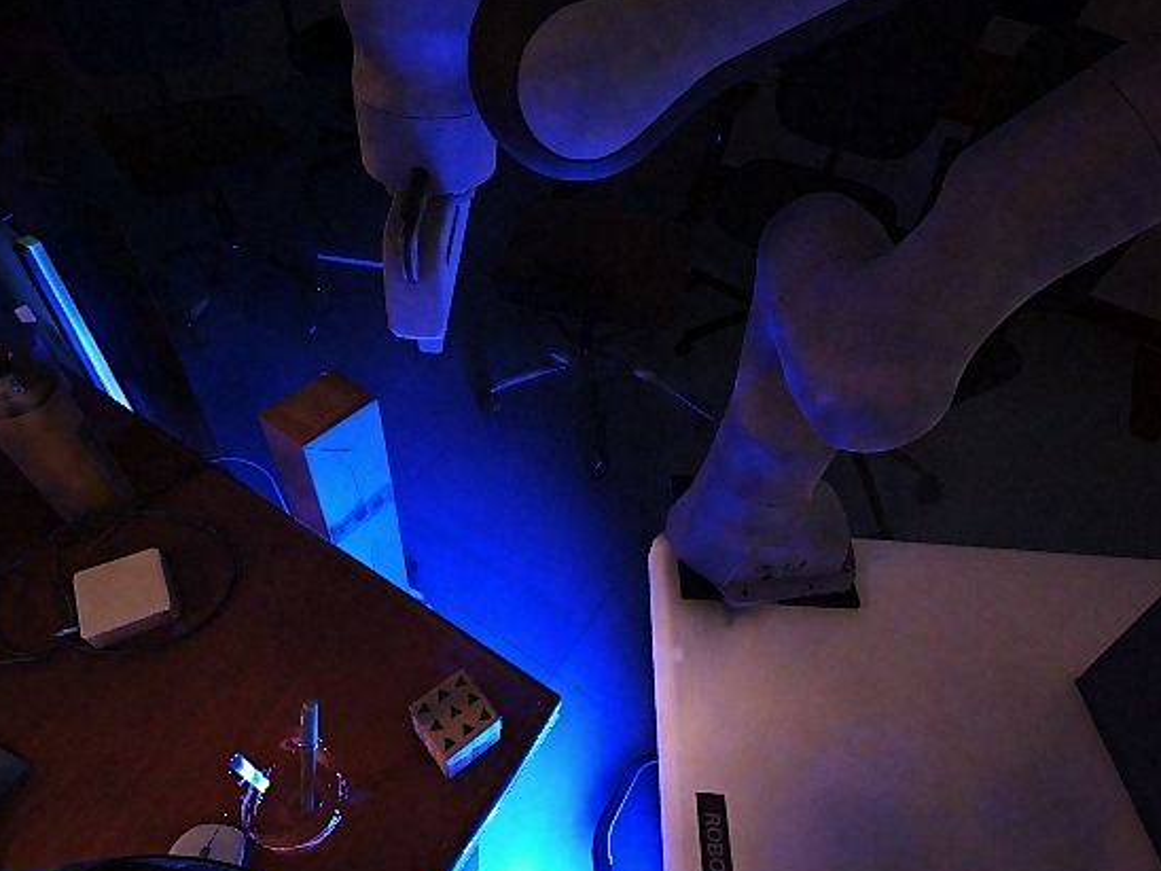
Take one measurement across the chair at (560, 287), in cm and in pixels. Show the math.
True span: about 45.6 cm
Opposite edges: (493, 286), (684, 291)
Span in pixels = sqrt((684 - 493)^2 + (291 - 286)^2) = 191 px
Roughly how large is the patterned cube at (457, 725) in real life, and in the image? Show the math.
True span: about 7.1 cm
Opposite edges: (431, 691), (479, 754)
Span in pixels = sqrt((479 - 431)^2 + (754 - 691)^2) = 79 px
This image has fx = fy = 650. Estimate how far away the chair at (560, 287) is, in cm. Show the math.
Distance from the camera = focal length * true span / span in pixels = 650 * 45.6 / 191 = 155.2 cm
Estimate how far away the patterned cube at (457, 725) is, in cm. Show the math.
Distance from the camera = focal length * true span / span in pixels = 650 * 7.1 / 79 = 58.4 cm
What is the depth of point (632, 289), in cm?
155.3
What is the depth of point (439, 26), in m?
0.342
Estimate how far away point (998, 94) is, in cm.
141.4
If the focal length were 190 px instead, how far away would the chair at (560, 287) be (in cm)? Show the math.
Distance from the camera = focal length * true span / span in pixels = 190 * 45.6 / 191 = 45.4 cm
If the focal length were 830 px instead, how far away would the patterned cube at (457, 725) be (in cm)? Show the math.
Distance from the camera = focal length * true span / span in pixels = 830 * 7.1 / 79 = 74.6 cm
